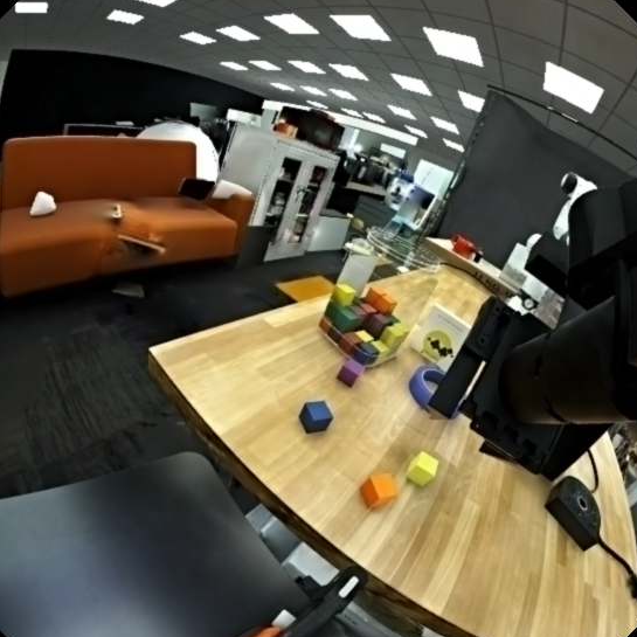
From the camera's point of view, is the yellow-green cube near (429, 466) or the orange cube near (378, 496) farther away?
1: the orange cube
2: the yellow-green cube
2
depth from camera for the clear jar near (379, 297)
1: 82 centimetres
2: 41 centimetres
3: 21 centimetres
2
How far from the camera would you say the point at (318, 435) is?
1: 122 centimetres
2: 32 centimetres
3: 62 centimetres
2
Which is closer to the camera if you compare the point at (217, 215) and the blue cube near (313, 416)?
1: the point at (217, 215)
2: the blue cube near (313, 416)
2
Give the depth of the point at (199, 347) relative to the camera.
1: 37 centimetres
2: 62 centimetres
1
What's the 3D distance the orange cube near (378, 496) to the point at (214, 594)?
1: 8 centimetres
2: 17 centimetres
2
